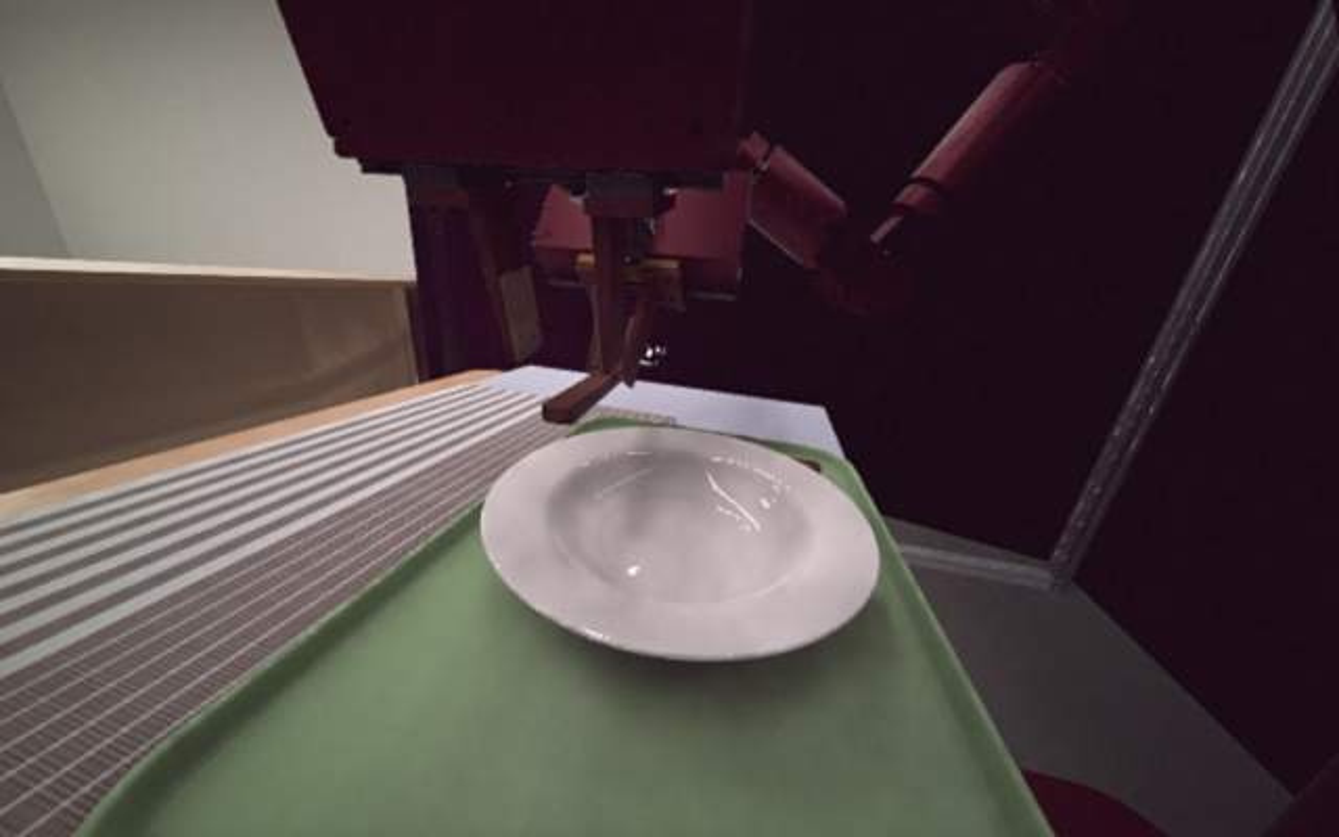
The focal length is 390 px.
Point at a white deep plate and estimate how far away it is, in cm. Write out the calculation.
Location: (609, 570)
Edges: (481, 522), (878, 566)
Apparent size = √((878 - 481)² + (566 - 522)²) = 399 px
True size ≈ 19.2 cm
Depth = focal length · true size / apparent size = 390 · 19.2 / 399 = 18.8 cm
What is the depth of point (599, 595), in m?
0.157
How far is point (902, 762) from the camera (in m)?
0.140
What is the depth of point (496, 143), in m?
0.127
